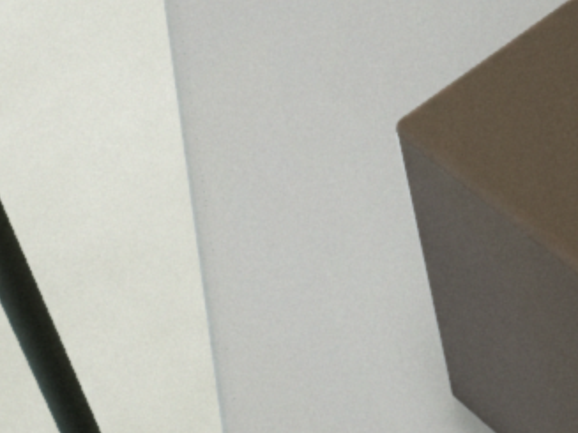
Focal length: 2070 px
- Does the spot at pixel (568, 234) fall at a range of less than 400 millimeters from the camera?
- Yes.
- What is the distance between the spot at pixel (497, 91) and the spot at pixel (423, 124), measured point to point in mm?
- ~13 millimeters.
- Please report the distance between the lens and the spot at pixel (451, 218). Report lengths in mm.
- ~334 millimeters.
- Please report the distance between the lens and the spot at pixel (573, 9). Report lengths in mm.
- ~341 millimeters.
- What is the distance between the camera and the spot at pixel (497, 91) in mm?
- ~332 millimeters.
